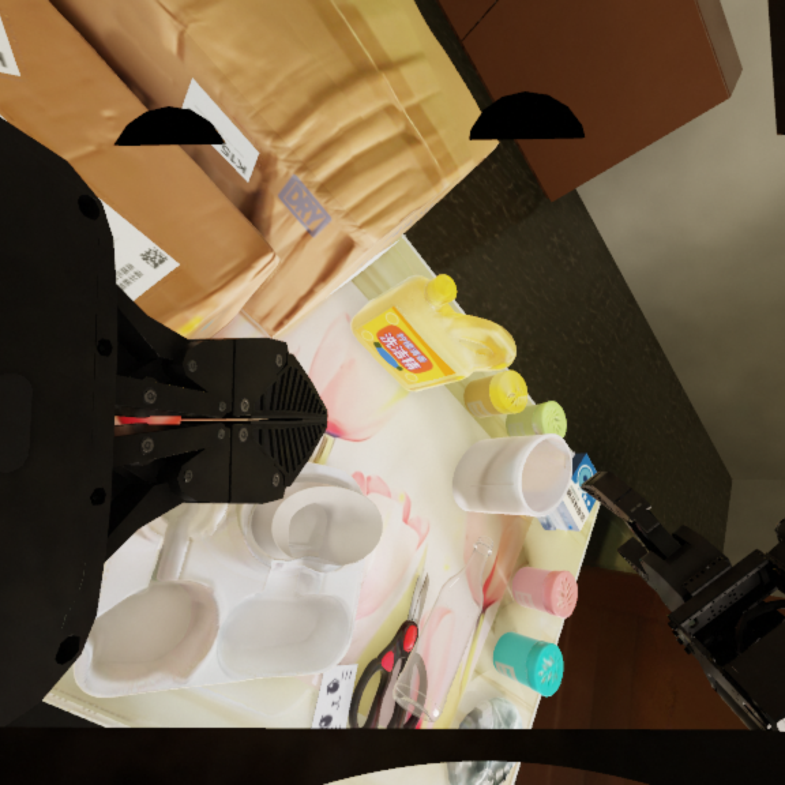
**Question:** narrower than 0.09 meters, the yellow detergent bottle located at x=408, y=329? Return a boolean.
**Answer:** False

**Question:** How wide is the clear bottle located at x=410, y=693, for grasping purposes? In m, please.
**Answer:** Approximately 0.056 meters

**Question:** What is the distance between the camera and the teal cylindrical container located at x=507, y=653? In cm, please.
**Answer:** Approximately 60.1 centimeters

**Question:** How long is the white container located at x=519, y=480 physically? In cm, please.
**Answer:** Approximately 16.5 centimeters

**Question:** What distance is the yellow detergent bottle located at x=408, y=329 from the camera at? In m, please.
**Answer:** Approximately 0.478 meters

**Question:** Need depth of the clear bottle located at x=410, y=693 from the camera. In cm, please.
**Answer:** Approximately 45.6 centimeters

